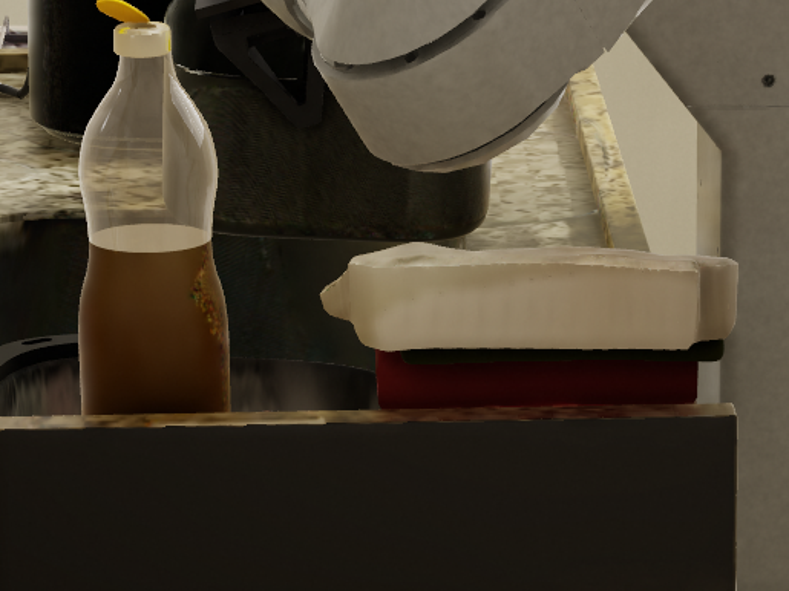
### width of the white folded cloth at (642, 284)? Give it in m. Return JSON.
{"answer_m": 0.05}

### Estimate the physical length of the white folded cloth at (642, 284) from the picture. Give it in m. Return JSON.
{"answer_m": 0.20}

### depth of the white folded cloth at (642, 284)
Give it in m. Return JSON.
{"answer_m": 2.30}

